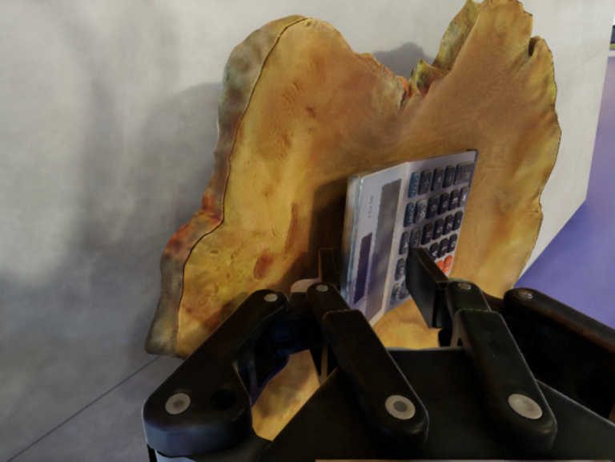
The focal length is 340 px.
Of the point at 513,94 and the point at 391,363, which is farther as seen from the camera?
the point at 513,94

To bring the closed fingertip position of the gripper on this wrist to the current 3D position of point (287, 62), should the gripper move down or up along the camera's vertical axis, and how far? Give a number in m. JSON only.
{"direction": "up", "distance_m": 0.072}

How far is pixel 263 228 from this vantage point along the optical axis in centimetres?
12.7

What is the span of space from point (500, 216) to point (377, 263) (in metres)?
0.157

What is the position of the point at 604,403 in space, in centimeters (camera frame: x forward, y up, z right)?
(9.7, -5.0, 8.5)

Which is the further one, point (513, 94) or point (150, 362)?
point (513, 94)

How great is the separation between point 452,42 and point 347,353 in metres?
0.149

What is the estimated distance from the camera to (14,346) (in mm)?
124

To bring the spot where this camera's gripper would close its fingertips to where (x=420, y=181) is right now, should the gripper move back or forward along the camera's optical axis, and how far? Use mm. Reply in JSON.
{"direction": "forward", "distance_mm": 23}

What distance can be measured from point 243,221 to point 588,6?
46.1 cm

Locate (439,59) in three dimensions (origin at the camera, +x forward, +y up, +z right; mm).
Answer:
(160, 81, 62)

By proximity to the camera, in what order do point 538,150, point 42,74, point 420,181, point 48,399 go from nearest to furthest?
point 42,74 → point 48,399 → point 420,181 → point 538,150

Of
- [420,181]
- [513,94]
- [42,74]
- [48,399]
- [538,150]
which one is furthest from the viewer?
[538,150]

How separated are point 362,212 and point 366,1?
118 millimetres

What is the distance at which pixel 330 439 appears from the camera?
0.068 m

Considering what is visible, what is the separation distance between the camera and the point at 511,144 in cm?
24.6

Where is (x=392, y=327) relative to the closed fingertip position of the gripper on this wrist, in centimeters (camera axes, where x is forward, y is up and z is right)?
(6.4, -4.8, 2.8)

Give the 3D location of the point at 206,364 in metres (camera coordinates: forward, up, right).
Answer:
(0.086, -0.034, -0.026)

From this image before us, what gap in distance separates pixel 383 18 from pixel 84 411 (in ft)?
0.805

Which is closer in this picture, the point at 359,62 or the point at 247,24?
the point at 359,62

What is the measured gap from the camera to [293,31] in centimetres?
10.3

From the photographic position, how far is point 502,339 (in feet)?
0.285

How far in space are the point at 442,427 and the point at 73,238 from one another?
0.441ft

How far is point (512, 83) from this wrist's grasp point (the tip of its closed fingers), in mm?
150

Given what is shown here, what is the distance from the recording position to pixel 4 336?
4.78 inches

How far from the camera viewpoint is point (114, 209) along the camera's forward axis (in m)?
0.133

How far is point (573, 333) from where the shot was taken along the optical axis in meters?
0.099
